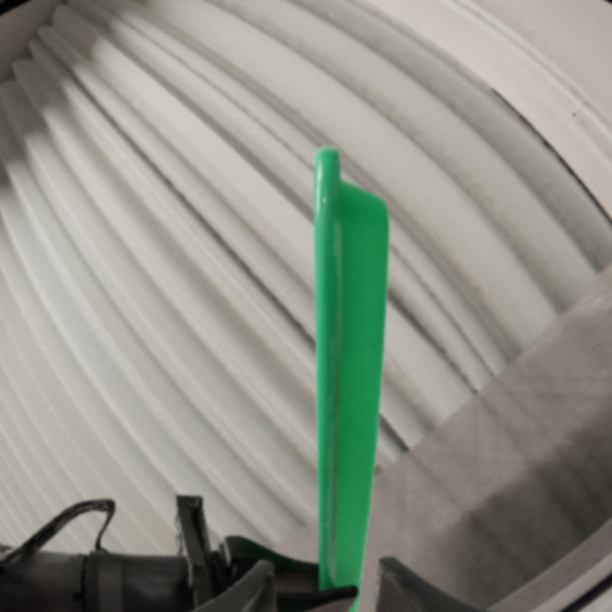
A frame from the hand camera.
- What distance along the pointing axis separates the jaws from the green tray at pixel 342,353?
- 0.033 meters
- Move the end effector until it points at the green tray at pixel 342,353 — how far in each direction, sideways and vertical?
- right: 0.006 meters, up: 0.070 meters
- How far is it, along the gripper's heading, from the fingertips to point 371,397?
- 0.046 meters
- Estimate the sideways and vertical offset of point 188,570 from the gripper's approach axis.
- left: 0.064 meters, down: 0.031 meters
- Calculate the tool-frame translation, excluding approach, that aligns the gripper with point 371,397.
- right: 0.018 meters, up: 0.053 meters
